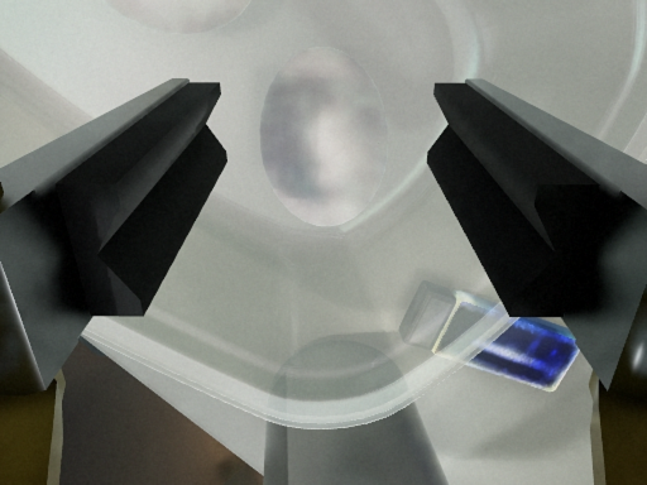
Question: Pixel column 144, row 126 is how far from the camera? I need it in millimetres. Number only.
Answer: 84

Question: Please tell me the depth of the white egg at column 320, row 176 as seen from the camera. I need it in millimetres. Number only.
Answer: 147

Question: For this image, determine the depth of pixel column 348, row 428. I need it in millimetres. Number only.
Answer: 156

